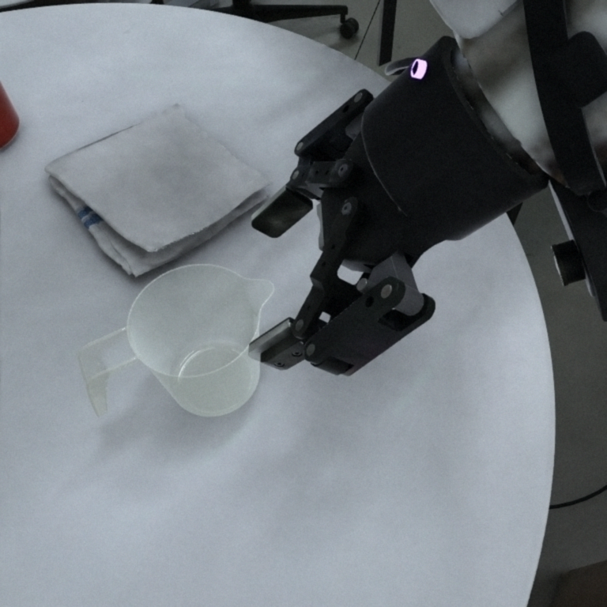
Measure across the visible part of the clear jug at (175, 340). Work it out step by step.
Physical span ~ 8.7 cm
Endpoints: (175, 268), (176, 401)
Apparent span = sqrt((176 - 175)**2 + (401 - 268)**2) = 133 px
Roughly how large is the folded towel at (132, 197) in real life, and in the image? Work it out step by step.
Physical span ~ 14.5 cm
Endpoints: (88, 230), (214, 139)
Apparent span = sqrt((214 - 88)**2 + (230 - 139)**2) = 155 px
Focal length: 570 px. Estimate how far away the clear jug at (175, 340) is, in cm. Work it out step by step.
Depth = focal length * physical span / apparent span = 570 * 8.7 / 133 = 37.3 cm
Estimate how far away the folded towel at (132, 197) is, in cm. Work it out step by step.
Depth = focal length * physical span / apparent span = 570 * 14.5 / 155 = 53.3 cm
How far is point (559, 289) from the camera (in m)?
1.349
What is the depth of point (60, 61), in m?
0.654
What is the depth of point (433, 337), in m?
0.436
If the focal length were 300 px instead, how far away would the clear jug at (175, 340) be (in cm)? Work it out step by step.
Depth = focal length * physical span / apparent span = 300 * 8.7 / 133 = 19.6 cm
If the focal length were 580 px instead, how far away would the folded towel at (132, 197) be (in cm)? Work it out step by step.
Depth = focal length * physical span / apparent span = 580 * 14.5 / 155 = 54.3 cm
